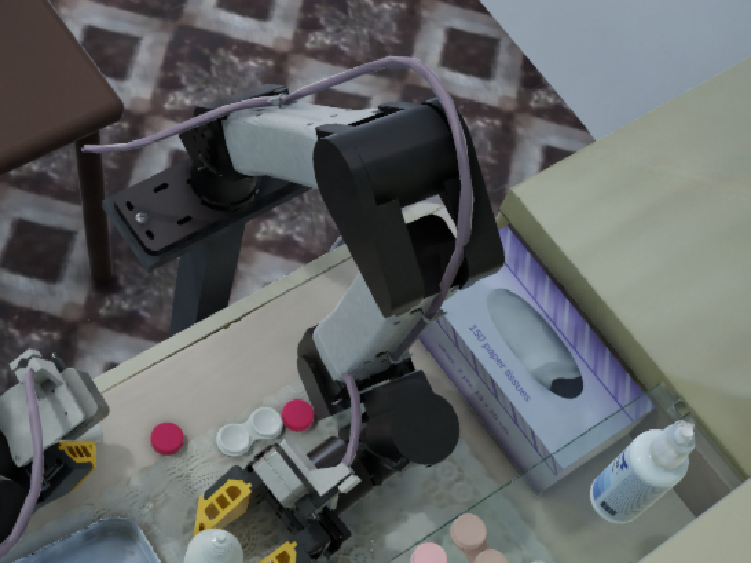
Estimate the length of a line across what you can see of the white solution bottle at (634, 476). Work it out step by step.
Physical span ≈ 4.2 cm
Edges: (616, 458), (657, 499)
Span in pixels = √((657 - 616)² + (499 - 458)²) = 58 px
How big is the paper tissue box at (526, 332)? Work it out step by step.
Physical span ≈ 9.8 cm
Edges: (494, 289), (560, 376)
Span in pixels = √((560 - 494)² + (376 - 289)²) = 109 px
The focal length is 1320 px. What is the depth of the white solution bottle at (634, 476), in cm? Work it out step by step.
Depth = focal length × physical span / span in pixels = 1320 × 4.2 / 58 = 95.6 cm
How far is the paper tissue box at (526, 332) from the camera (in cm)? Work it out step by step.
Depth = focal length × physical span / span in pixels = 1320 × 9.8 / 109 = 118.7 cm
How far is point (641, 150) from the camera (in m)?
1.210
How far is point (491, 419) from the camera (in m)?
1.164
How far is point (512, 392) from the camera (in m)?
1.125
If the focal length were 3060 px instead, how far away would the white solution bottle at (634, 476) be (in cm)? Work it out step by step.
Depth = focal length × physical span / span in pixels = 3060 × 4.2 / 58 = 221.6 cm
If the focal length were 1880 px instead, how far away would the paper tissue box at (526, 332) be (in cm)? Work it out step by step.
Depth = focal length × physical span / span in pixels = 1880 × 9.8 / 109 = 169.0 cm
